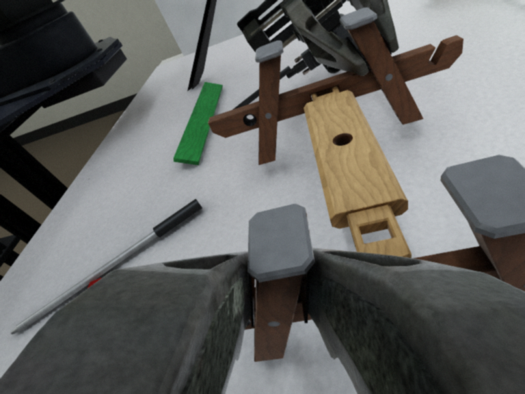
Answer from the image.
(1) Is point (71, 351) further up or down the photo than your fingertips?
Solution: Point (71, 351) is further down in the photo.
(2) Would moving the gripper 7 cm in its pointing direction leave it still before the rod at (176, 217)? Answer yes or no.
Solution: Yes.
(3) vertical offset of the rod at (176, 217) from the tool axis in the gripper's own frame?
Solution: Move the gripper 1.8 cm down.
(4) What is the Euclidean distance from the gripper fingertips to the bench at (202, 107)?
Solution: It's 34.1 cm.
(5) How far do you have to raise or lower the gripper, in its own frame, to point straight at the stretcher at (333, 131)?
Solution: It's 5.4 cm up.
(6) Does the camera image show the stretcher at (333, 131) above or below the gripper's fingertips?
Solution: In the camera image, the stretcher at (333, 131) is above the gripper's fingertips.
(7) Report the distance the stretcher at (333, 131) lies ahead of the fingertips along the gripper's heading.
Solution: The stretcher is 8.2 cm ahead.
